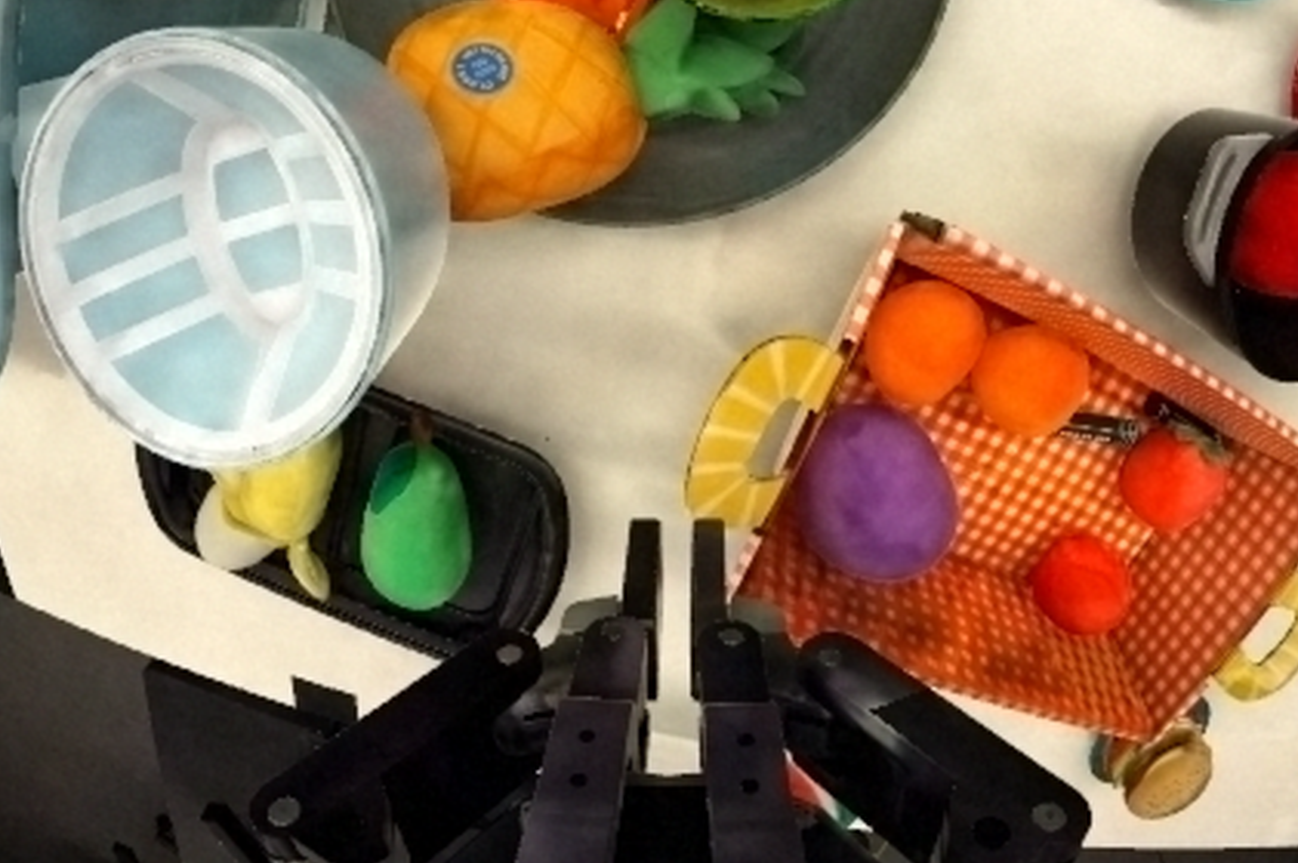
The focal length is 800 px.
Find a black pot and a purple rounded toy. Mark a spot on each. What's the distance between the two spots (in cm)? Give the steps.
Black pot: pixel (1281, 349), depth ~ 30.3 cm
Purple rounded toy: pixel (889, 473), depth ~ 32.6 cm
Gap across the image ~ 20.2 cm
Depth gap = 32.6 - 30.3 = 2.3 cm
Distance = sqrt(gap across the image**2 + depth gap**2) = sqrt(20.2**2 + 2.3**2) = 20.3 cm
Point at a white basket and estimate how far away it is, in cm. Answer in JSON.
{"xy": [242, 294], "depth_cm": 20.8}
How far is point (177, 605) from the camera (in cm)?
46.2
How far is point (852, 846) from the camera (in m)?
0.10
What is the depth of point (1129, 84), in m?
0.30
